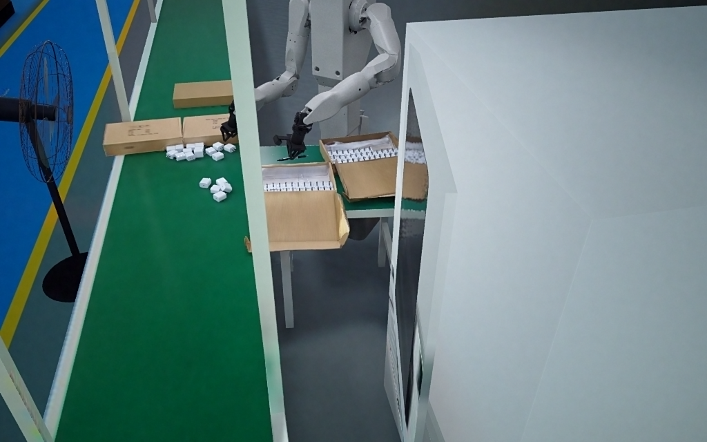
[request] How far is the shut box at (184, 92) from me, looking through this camera? [m]
[reply] 3.41
[request] How far is pixel (151, 340) from me, looking through this camera? [m]
[reply] 1.89
[request] How far is pixel (178, 256) from me, looking through this camera? [m]
[reply] 2.25
